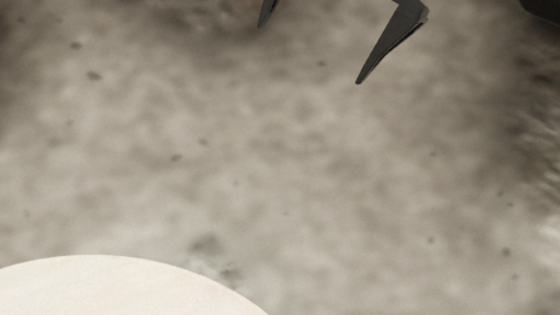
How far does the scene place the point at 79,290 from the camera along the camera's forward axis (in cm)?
135.3

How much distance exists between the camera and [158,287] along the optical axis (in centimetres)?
135.5

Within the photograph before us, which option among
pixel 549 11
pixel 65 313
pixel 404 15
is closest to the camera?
pixel 65 313

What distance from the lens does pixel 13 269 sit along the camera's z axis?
4.469 ft

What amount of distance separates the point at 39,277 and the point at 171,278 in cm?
8.3

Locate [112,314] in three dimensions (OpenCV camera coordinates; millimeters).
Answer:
(-105, 98, 1341)

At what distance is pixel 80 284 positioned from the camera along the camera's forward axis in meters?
1.355

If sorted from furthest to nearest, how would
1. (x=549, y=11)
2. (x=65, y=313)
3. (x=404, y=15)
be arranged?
(x=549, y=11)
(x=404, y=15)
(x=65, y=313)

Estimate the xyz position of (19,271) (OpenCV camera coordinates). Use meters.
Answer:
(-0.166, 0.073, 1.361)

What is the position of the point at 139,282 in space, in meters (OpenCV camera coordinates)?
(-0.089, 0.079, 1.357)

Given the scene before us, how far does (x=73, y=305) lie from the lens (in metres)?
1.345

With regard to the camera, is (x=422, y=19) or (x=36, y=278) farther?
(x=422, y=19)

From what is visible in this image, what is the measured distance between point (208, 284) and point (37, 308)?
0.108 metres

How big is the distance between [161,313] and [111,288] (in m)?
0.038

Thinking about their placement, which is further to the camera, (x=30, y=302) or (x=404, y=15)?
(x=404, y=15)

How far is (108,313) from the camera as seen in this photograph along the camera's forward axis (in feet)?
4.402

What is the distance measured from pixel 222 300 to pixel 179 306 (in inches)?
1.07

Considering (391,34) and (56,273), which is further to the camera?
(391,34)

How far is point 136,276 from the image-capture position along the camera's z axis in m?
1.360

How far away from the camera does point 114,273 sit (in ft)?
4.465

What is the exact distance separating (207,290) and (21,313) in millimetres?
118

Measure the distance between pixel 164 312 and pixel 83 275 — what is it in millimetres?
59

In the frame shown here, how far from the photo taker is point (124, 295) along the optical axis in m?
1.350
